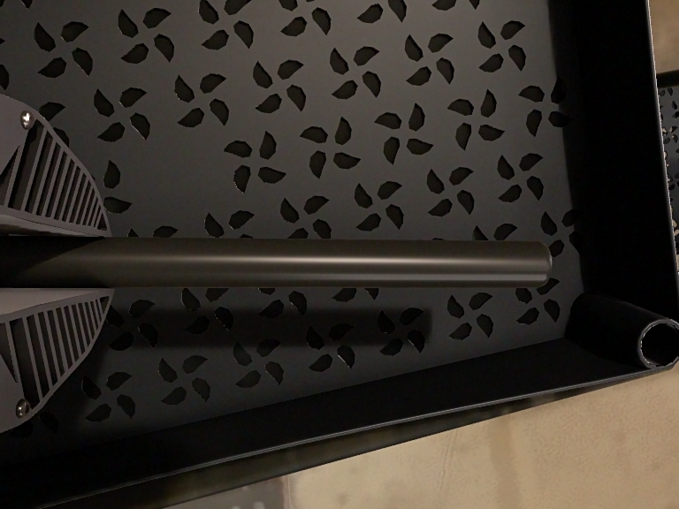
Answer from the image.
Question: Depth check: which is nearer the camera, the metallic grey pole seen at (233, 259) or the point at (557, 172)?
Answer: The metallic grey pole seen at (233, 259) is nearer the lens.

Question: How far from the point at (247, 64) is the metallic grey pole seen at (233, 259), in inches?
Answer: The distance is about 3.9 inches.

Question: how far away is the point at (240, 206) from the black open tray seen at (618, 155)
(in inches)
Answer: roughly 5.5 inches

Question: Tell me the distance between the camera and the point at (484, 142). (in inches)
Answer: It's about 10.5 inches away.

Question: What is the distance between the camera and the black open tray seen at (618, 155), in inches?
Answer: About 9.9 inches from the camera.

